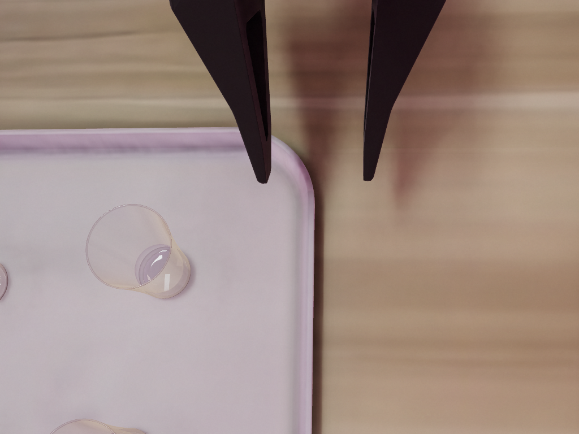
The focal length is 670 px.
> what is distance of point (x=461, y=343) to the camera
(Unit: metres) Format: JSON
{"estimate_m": 0.290}
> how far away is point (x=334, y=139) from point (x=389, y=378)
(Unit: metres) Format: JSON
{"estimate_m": 0.114}
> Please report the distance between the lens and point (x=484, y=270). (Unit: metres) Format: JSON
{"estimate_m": 0.297}
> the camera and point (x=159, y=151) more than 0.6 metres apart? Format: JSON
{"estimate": false}
